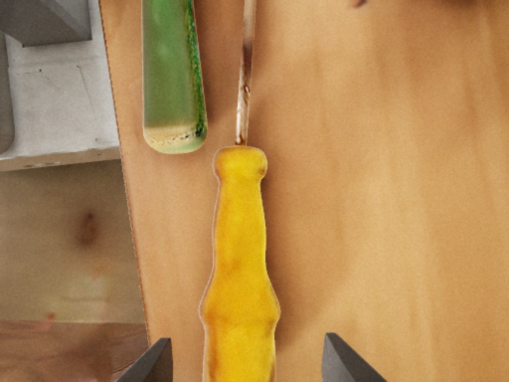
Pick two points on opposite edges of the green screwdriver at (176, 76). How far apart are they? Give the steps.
Real size: about 1.9 cm
Edges: (142, 77), (201, 76)
Size in pixels = sqrt((201 - 142)^2 + (77 - 76)^2) = 59 px
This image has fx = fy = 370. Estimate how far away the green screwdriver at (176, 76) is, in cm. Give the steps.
Distance = focal length * real size / size in pixels = 370 * 1.9 / 59 = 11.9 cm
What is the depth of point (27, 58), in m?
0.638
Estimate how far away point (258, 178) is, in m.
0.123
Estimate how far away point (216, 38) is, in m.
0.136
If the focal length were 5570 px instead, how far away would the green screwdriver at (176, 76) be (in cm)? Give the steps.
Distance = focal length * real size / size in pixels = 5570 * 1.9 / 59 = 179.4 cm
